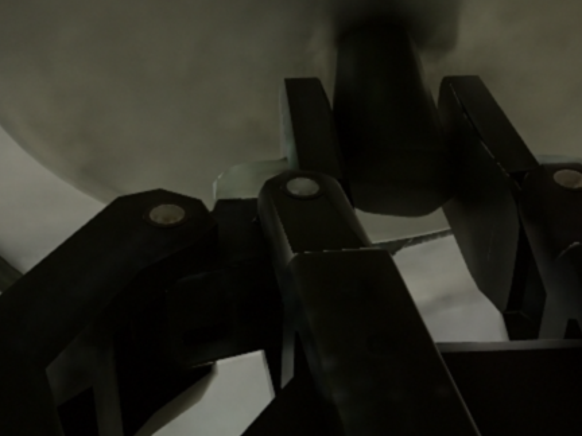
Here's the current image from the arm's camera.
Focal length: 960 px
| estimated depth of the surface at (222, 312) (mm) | 125 |
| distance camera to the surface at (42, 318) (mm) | 101 |
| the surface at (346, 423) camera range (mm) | 84 |
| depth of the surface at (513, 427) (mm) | 93 |
